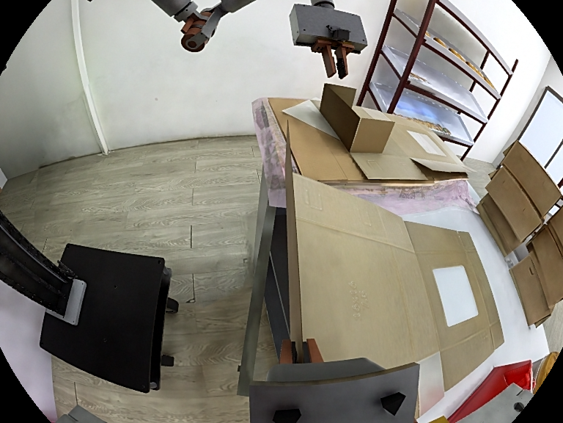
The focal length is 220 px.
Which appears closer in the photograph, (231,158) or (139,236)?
(139,236)

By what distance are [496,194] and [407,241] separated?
31.3 centimetres

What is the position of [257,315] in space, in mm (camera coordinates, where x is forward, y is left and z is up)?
(245, 30, -129)

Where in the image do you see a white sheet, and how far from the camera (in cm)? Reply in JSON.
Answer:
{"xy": [301, 114], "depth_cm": 43.3}

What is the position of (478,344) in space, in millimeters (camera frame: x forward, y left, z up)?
(196, -322, -218)

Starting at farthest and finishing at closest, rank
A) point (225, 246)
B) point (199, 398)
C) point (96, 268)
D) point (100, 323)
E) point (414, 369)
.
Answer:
1. point (225, 246)
2. point (199, 398)
3. point (96, 268)
4. point (100, 323)
5. point (414, 369)

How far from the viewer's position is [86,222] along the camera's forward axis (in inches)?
41.59

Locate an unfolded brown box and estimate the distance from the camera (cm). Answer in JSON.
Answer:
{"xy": [385, 153], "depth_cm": 38.7}

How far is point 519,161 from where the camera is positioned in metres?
0.250

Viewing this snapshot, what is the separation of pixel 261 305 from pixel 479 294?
15.50 inches

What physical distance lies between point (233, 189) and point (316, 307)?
134.1 cm

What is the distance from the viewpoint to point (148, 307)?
1.800 feet

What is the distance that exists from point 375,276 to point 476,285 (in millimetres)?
272

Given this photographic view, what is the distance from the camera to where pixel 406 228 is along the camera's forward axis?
32.7 centimetres

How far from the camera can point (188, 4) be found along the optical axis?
0.306m

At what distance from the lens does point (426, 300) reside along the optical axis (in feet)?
0.794

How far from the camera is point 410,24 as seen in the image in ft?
3.125

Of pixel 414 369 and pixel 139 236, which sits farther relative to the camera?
pixel 139 236

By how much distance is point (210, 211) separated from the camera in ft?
4.253
